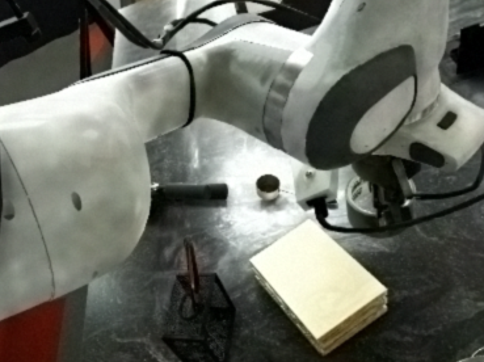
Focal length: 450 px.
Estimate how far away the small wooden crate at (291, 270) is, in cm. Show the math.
Real size: about 16.5 cm
Opposite edges: (281, 237), (360, 330)
Size in pixels = sqrt((360 - 281)^2 + (330 - 237)^2) = 122 px
Depth = focal length * real size / size in pixels = 450 * 16.5 / 122 = 60.9 cm
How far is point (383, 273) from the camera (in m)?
0.650
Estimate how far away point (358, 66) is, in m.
0.324
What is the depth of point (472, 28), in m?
0.771
